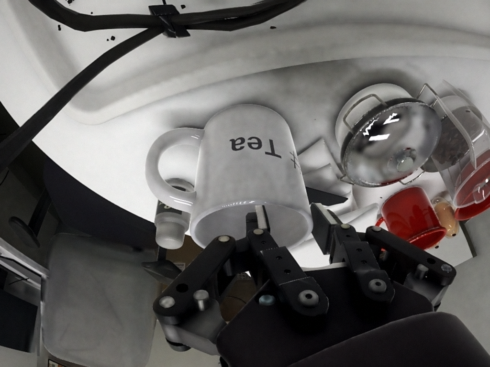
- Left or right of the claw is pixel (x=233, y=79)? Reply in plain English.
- To bring the tool in line with pixel (x=233, y=79), nudge it left.
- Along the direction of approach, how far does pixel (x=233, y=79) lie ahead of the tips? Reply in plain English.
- Pixel (x=233, y=79) lies ahead of the gripper tips, along the gripper axis, by 2.6cm.
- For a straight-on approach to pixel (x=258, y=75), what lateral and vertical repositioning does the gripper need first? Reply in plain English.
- In the wrist camera view, aligning the jaws with pixel (x=258, y=75) takes a move of 2.0cm to the left and 10.2cm up.
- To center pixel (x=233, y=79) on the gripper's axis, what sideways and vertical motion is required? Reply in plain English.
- Aligning the claw with pixel (x=233, y=79) in the tool frame takes 3.9cm to the left and 10.0cm up.
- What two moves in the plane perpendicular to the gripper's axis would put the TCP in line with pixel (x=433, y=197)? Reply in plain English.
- In gripper coordinates, pointing the fingers straight at pixel (x=433, y=197) calls for a shift of 29.7cm to the right and 4.2cm down.
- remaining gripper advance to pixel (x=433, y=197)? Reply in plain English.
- Depth-wise, along the approach, pixel (x=433, y=197) lies in front of the fingers by 12.4cm.
